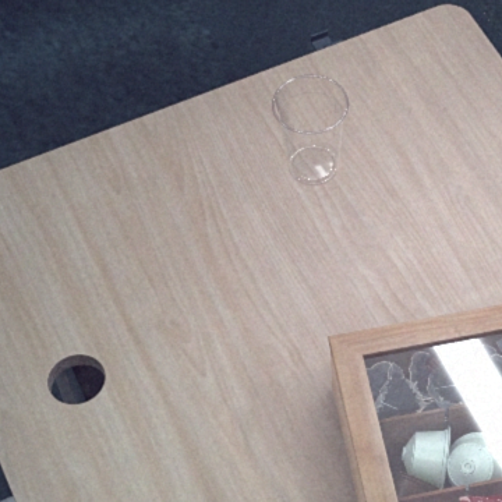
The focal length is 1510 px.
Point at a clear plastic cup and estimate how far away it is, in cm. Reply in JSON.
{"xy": [297, 109], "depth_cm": 141.2}
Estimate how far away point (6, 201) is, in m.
1.412
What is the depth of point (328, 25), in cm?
244.0
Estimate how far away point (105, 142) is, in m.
1.453
